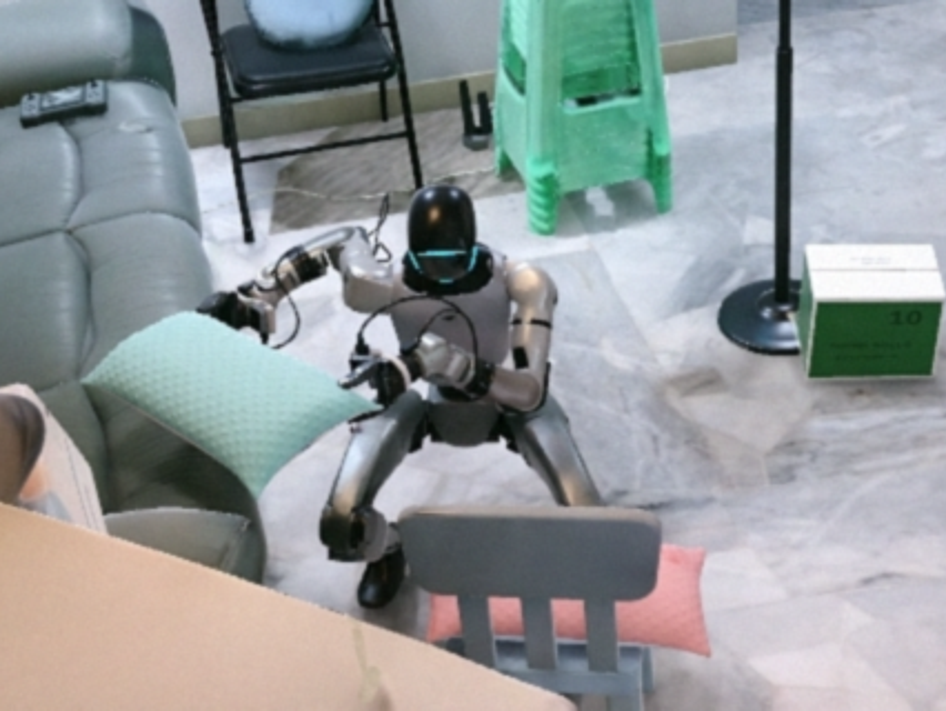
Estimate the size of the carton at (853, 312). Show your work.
Real span ≈ 30.9 cm
Opposite edges: (797, 312), (943, 312)
Apparent span = 943 − 797 = 146 px
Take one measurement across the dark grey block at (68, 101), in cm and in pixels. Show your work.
Real span ≈ 19.6 cm
Opposite edges: (20, 111), (108, 94)
Apparent span = √((108 − 20)² + (111 − 94)²) = 90 px
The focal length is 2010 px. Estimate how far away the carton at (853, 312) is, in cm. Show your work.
Depth = focal length × real span / apparent span = 2010 × 30.9 / 146 = 425.4 cm
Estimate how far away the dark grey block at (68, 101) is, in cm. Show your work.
Depth = focal length × real span / apparent span = 2010 × 19.6 / 90 = 437.7 cm
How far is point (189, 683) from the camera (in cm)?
206.4
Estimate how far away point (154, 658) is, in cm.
207.9
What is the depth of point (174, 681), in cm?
206.2
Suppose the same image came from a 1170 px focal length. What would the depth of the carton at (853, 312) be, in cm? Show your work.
Depth = focal length × real span / apparent span = 1170 × 30.9 / 146 = 247.6 cm
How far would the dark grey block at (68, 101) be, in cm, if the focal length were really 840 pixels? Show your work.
Depth = focal length × real span / apparent span = 840 × 19.6 / 90 = 182.9 cm
